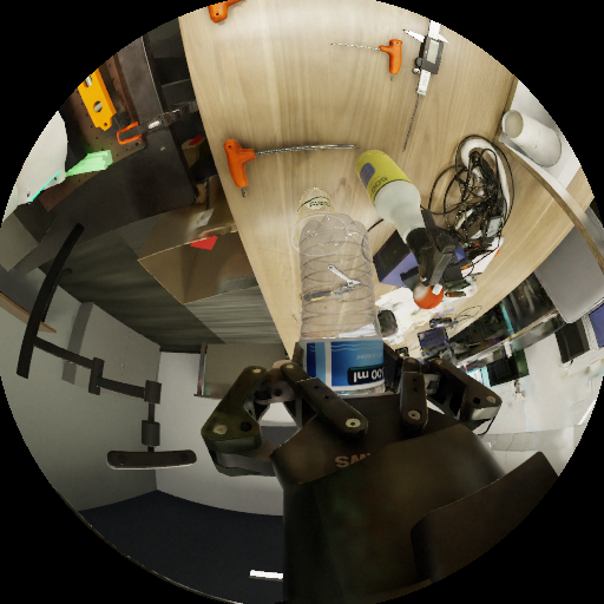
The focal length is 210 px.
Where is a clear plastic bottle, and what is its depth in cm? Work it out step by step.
Location: (328, 271)
Endpoints: (302, 305), (375, 302)
Apparent size = sqrt((375 - 302)**2 + (305 - 302)**2) = 73 px
Actual size ~ 5.4 cm
Depth = focal length * actual size / apparent size = 210 * 5.4 / 73 = 15.5 cm
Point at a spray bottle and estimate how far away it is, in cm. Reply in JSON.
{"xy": [380, 172], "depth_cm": 24.7}
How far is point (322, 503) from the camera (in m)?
0.032
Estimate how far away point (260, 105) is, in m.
0.216
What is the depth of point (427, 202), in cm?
37.5
